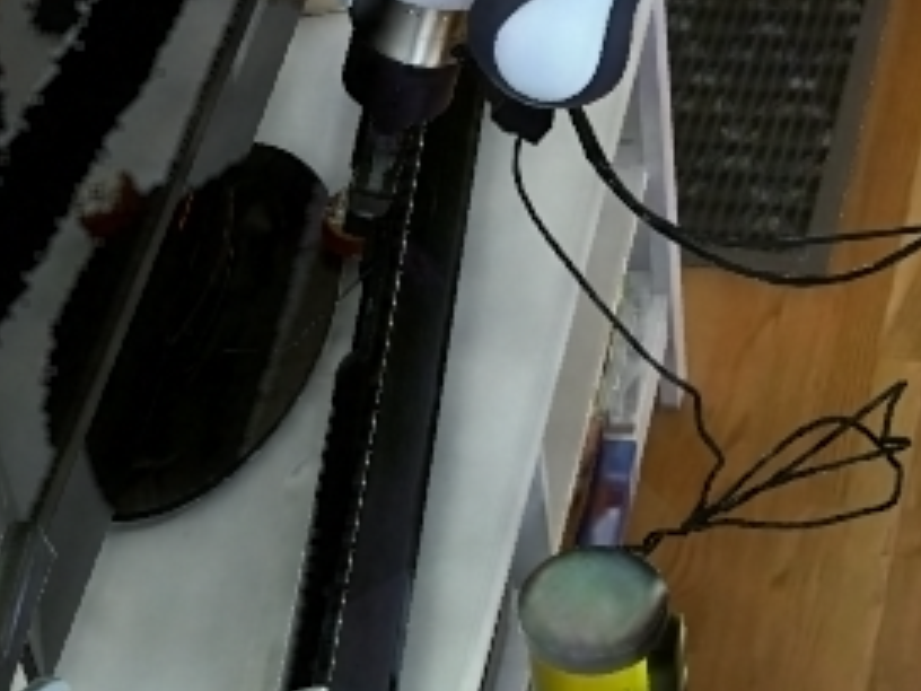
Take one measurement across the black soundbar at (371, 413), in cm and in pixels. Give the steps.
Physical span ≈ 7.6 cm
Edge pixels: (328, 407), (436, 423)
Span in the image = √((436 - 328)² + (423 - 407)²) = 109 px
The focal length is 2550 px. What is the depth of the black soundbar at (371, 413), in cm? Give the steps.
Depth = focal length · physical span / span in the image = 2550 · 7.6 / 109 = 177.8 cm
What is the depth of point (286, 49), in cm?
202.7
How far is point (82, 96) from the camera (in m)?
1.606
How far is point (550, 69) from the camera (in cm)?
152.5
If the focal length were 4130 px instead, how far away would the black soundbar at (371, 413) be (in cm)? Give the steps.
Depth = focal length · physical span / span in the image = 4130 · 7.6 / 109 = 288.0 cm
